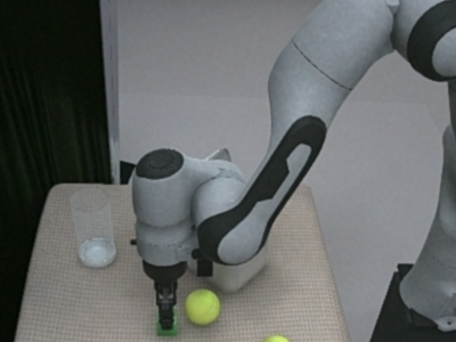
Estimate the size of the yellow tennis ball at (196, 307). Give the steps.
Real size ≈ 6.6 cm
Endpoints: (184, 307), (220, 307)
Size in pixels = 220 − 184 = 36 px
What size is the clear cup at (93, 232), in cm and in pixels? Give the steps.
Real size ≈ 16.7 cm
Endpoints: (87, 185), (98, 266)
Size in pixels = √((98 − 87)² + (266 − 185)²) = 82 px
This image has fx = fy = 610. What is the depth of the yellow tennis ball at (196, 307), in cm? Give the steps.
Distance from the camera = focal length × real size / size in pixels = 610 × 6.6 / 36 = 111.8 cm
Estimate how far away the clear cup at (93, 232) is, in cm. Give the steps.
Distance from the camera = focal length × real size / size in pixels = 610 × 16.7 / 82 = 124.2 cm
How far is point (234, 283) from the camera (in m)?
1.226
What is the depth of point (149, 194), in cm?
87.8
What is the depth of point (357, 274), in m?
2.250
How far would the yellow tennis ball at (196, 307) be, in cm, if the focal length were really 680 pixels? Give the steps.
Distance from the camera = focal length × real size / size in pixels = 680 × 6.6 / 36 = 124.7 cm
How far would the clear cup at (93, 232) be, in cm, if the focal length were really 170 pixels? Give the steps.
Distance from the camera = focal length × real size / size in pixels = 170 × 16.7 / 82 = 34.6 cm
